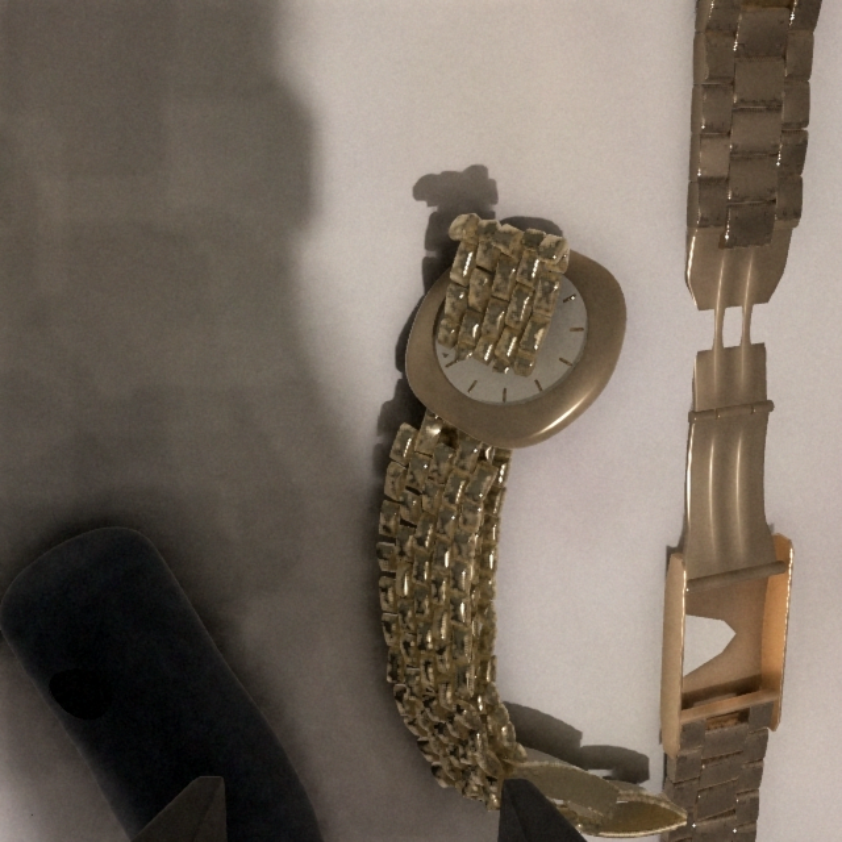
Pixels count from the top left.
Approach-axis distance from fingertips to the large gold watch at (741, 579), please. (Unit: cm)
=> Approximately 7.6 cm.
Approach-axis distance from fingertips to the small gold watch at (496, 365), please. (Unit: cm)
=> Approximately 5.2 cm.
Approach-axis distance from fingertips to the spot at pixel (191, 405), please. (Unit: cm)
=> Approximately 5.3 cm.
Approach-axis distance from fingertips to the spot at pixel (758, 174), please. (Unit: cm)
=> Approximately 8.3 cm.
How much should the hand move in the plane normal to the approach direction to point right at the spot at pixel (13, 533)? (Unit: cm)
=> The in-plane displacement from the gripper axis to the spot at pixel (13, 533) amounts to 5.2 cm to the left and 1.6 cm up.
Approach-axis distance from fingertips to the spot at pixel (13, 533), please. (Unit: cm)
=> Approximately 4.3 cm.
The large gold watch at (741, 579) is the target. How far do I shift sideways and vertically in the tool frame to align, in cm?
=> Go 7.2 cm to the right and 1.3 cm down.
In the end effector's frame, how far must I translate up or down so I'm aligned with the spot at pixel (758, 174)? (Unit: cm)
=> The gripper's vertical error to the spot at pixel (758, 174), expressed in its own frame, is 6.4 cm up.
